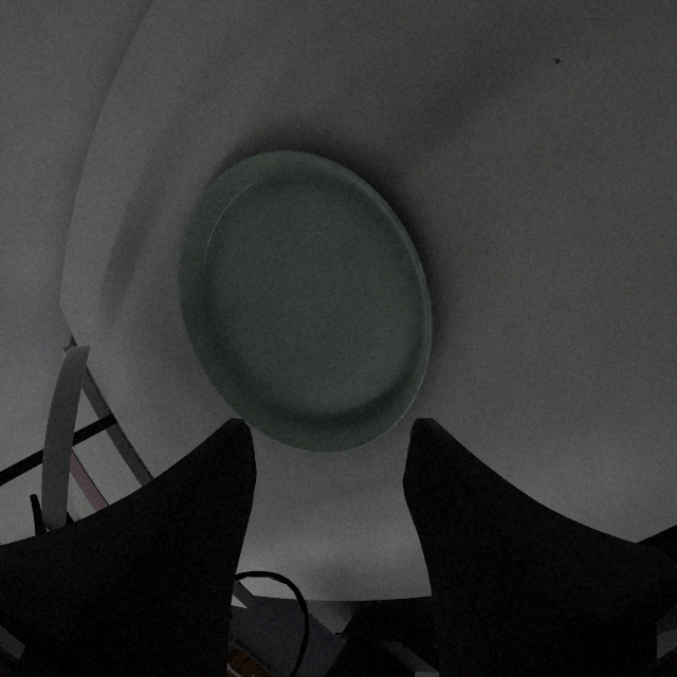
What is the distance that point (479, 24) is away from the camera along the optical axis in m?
0.111

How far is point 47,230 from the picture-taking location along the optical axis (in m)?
0.351

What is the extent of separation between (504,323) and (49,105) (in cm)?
45.0

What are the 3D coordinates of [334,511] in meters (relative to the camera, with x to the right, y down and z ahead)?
(-0.003, 0.142, 0.265)

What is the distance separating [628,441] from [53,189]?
595 mm

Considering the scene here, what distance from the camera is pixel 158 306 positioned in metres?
0.301

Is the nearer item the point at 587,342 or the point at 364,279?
the point at 587,342

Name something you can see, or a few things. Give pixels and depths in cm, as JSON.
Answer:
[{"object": "green round dish", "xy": [328, 258], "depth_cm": 19.1}]

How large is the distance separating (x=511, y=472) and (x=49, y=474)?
0.992ft

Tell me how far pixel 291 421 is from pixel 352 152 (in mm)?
179

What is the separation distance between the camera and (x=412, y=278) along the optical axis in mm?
171

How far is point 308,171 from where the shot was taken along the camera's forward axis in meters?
0.177

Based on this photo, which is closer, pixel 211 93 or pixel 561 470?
pixel 561 470

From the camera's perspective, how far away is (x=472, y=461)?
0.203 ft

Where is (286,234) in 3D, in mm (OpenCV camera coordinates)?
(-31, -62, 200)

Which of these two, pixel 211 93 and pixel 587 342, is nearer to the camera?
pixel 587 342

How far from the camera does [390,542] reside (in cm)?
24.5

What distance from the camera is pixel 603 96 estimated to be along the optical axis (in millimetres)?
97
